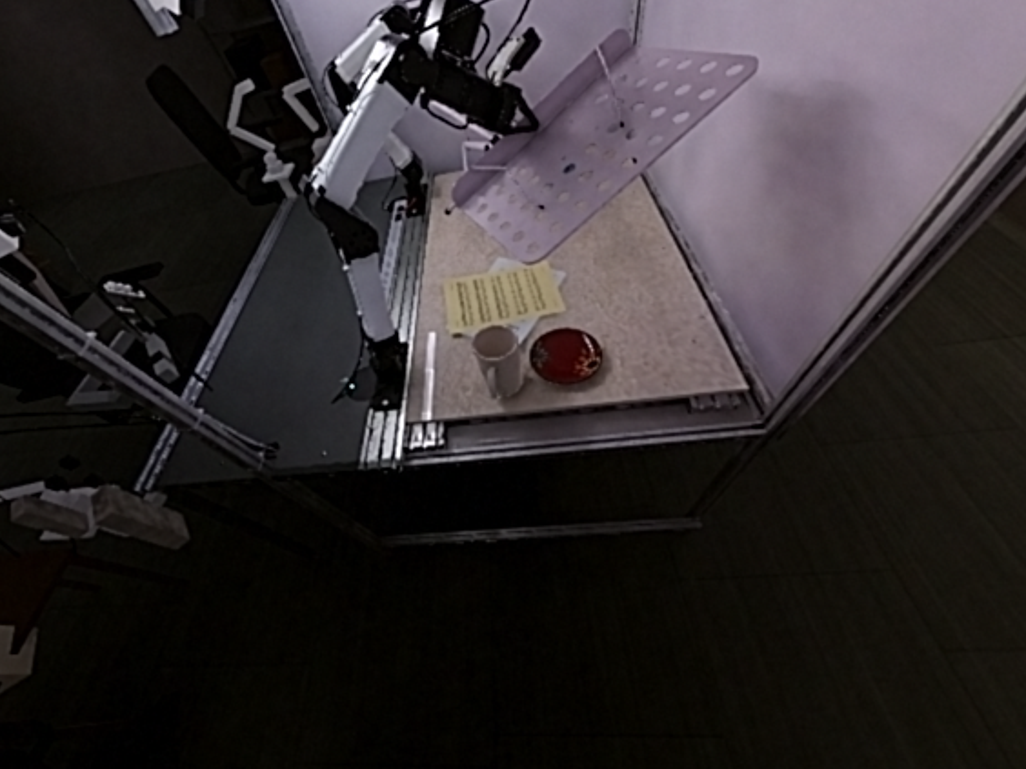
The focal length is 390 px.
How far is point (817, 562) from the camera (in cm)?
120.1
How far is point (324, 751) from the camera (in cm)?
115.8
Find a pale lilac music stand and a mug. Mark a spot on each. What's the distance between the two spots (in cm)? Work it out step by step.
Pale lilac music stand: pixel (544, 159), depth: about 65.8 cm
Mug: pixel (490, 340), depth: about 83.9 cm
Difference in the image plane: about 30.0 cm
Depth difference = 83.9 - 65.8 = 18.1 cm
Straight-line distance = sqrt(difference in the image plane^2 + depth difference^2) = sqrt(30.0^2 + 18.1^2) = 35.0 cm
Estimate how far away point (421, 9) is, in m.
1.020
